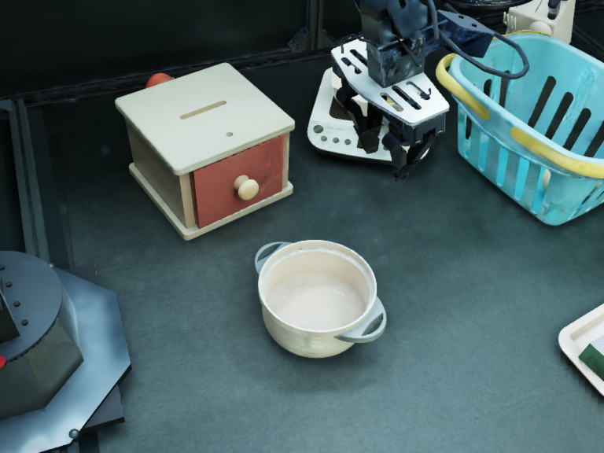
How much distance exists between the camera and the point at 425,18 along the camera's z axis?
56.8 centimetres

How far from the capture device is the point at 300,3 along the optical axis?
95.4 centimetres

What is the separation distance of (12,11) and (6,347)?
0.494 meters

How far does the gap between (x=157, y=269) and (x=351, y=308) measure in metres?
0.212

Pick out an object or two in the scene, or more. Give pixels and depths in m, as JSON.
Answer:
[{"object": "wooden box", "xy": [218, 135], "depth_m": 0.688}, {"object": "light blue basket", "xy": [528, 148], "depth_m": 0.687}, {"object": "beige pot", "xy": [310, 294], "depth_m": 0.676}]

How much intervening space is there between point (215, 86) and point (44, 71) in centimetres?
28.7

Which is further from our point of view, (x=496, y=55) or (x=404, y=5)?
(x=496, y=55)

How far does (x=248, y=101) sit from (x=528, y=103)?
1.270ft

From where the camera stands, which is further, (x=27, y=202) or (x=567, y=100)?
(x=567, y=100)

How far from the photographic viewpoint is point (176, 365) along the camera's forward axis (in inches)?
24.15

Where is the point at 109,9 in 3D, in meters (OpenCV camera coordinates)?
(-0.254, -0.287, 0.856)

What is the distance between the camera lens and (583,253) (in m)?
0.735

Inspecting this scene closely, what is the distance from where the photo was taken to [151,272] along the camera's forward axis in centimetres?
69.2

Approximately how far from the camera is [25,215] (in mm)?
718

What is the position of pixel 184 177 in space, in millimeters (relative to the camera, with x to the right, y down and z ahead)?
(-122, -51, 671)

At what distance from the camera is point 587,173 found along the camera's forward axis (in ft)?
2.130

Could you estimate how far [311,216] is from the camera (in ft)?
2.494

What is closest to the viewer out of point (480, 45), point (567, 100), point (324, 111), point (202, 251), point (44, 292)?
point (44, 292)
